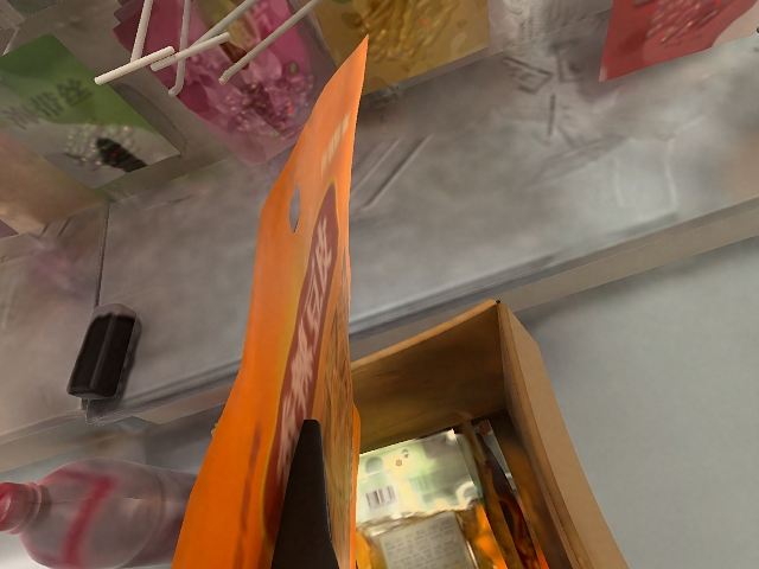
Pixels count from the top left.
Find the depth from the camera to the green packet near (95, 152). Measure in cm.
49.9 centimetres or so.
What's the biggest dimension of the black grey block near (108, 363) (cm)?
About 11.5 centimetres.
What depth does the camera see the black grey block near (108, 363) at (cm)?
53.4 centimetres or so.
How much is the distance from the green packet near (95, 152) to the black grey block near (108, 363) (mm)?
Approximately 237 millimetres.
